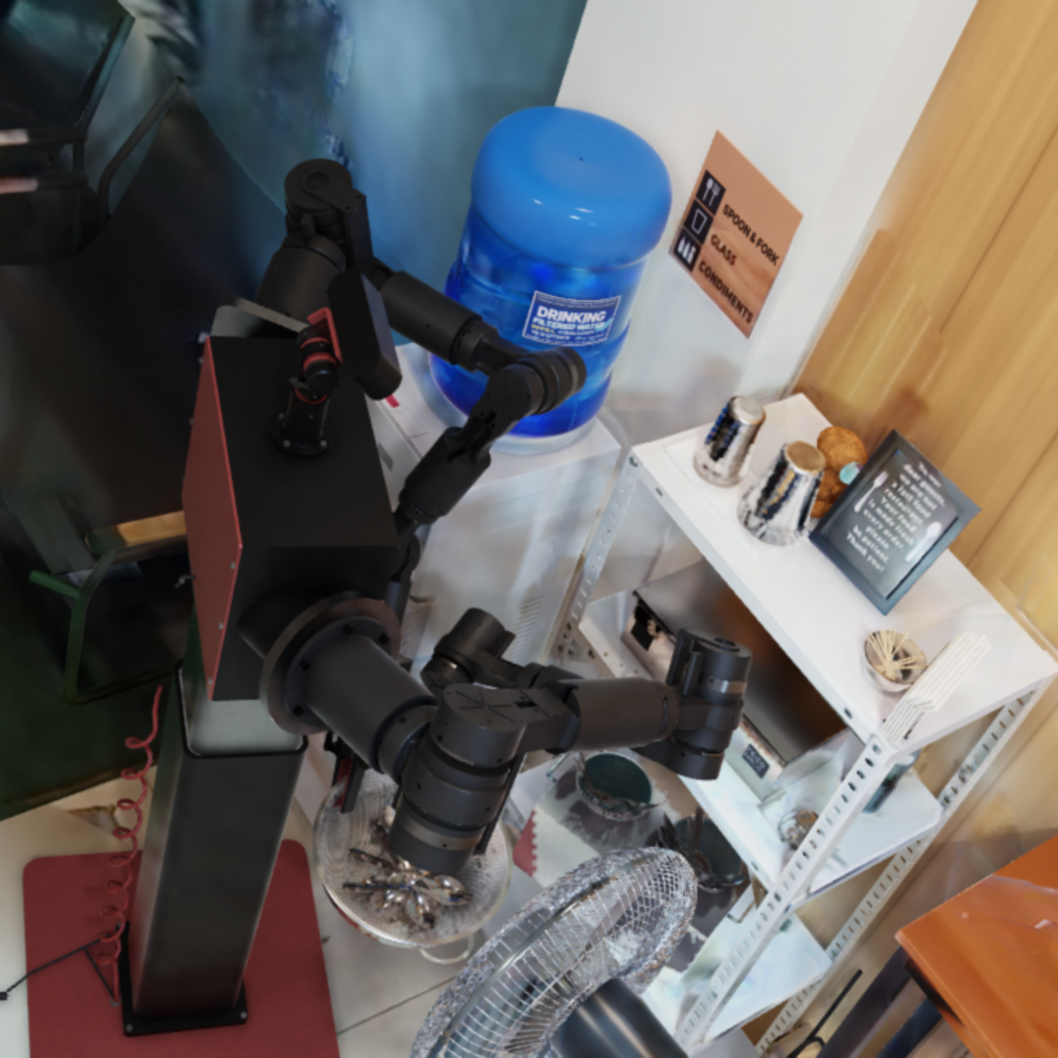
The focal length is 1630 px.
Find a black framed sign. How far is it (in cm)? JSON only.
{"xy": [898, 548], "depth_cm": 192.8}
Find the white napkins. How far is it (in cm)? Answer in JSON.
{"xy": [967, 650], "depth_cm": 180.9}
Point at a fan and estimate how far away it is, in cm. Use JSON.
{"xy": [569, 1025], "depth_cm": 187.7}
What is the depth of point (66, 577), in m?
3.077
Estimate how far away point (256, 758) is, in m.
2.063
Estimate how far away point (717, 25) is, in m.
2.024
